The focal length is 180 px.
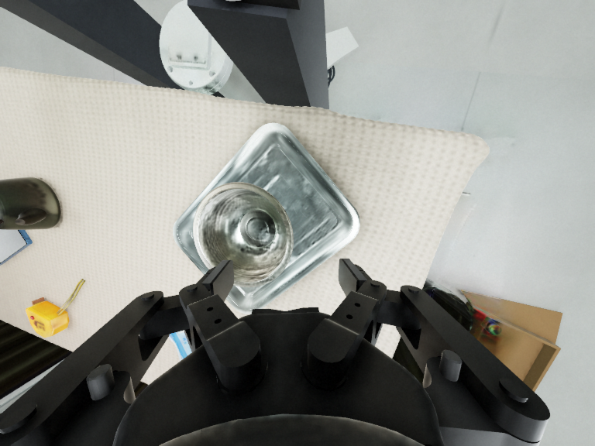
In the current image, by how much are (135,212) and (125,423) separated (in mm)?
379

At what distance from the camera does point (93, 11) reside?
0.389 m

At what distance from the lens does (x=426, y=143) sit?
0.212 metres

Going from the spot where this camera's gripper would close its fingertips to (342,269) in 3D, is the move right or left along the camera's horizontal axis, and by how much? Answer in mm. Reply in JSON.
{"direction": "right", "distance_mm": 43}

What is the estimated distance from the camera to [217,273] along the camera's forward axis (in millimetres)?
114

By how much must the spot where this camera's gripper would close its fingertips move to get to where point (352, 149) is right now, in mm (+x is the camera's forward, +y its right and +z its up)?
(80, 80, 133)

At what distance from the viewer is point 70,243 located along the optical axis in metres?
0.368

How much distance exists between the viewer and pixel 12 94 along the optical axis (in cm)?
31.9

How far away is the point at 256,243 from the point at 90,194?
1.115 ft

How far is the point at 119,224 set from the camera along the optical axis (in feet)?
1.089

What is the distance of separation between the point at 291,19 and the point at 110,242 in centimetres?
48.6

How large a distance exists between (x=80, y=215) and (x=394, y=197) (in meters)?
0.566

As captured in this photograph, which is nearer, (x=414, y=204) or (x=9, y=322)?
(x=414, y=204)

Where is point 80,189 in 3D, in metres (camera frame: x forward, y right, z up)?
(0.333, -0.411, 0.064)

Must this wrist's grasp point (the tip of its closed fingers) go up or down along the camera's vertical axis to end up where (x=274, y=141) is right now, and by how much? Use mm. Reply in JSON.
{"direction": "up", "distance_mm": 148}

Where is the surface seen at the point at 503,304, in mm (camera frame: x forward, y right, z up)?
(903, 1059, -419)

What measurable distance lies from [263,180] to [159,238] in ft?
0.752

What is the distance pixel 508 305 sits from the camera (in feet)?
2.951

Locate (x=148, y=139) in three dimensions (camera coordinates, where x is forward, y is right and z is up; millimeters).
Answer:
(284, -241, 134)

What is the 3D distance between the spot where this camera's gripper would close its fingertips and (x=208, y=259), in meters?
0.143

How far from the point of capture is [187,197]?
0.291 metres

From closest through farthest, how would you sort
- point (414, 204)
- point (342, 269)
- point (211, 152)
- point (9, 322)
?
1. point (342, 269)
2. point (414, 204)
3. point (211, 152)
4. point (9, 322)

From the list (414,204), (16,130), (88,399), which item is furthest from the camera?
(16,130)

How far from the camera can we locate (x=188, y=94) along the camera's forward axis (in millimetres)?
256

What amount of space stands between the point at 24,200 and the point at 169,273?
0.904ft

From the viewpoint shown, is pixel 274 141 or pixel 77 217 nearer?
pixel 274 141

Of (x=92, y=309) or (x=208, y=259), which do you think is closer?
(x=208, y=259)
